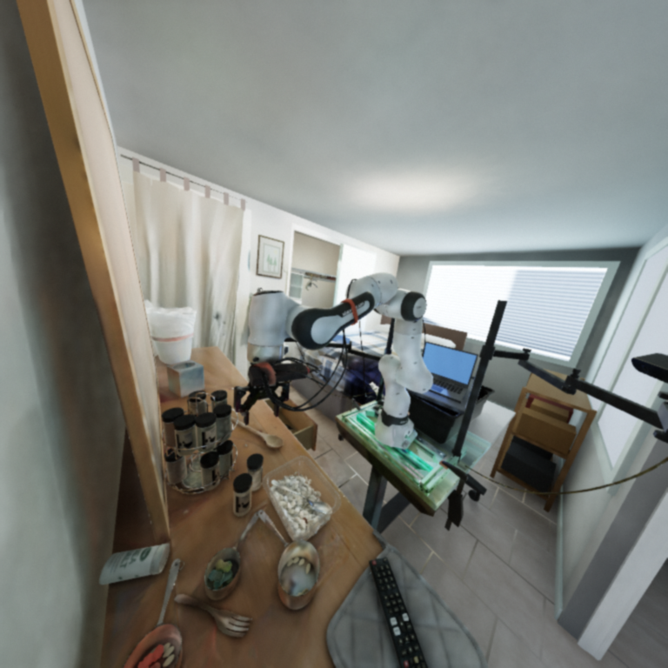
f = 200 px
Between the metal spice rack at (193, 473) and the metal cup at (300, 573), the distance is 391 mm.
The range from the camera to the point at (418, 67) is 739 mm.
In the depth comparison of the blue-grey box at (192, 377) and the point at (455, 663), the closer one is the point at (455, 663).
